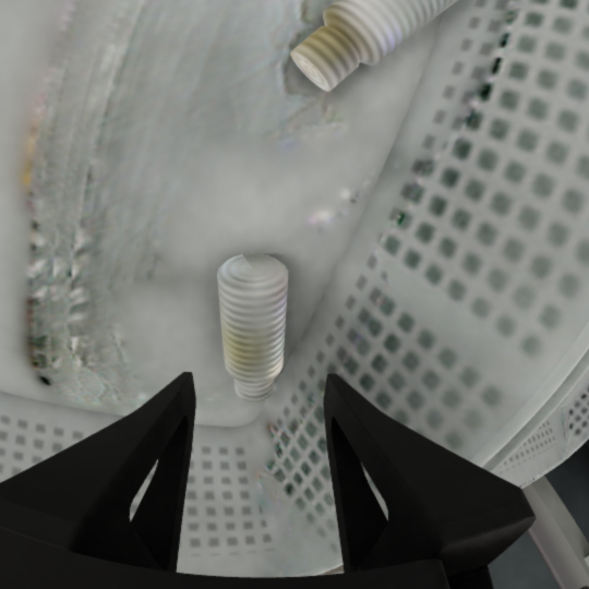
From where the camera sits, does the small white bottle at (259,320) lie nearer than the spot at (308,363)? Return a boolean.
true
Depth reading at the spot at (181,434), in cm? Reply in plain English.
In this image, the depth of the spot at (181,434) is roughly 10 cm.
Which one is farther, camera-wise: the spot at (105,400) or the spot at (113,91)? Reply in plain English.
In terms of distance to the camera, between the spot at (105,400) and the spot at (113,91) the larger belongs to the spot at (105,400).
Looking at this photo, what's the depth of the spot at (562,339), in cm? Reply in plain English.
In camera coordinates, the spot at (562,339) has a depth of 9 cm.
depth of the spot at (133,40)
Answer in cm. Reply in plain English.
The spot at (133,40) appears at a camera distance of 9 cm.
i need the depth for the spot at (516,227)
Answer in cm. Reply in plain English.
The scene depth at the spot at (516,227) is 10 cm.
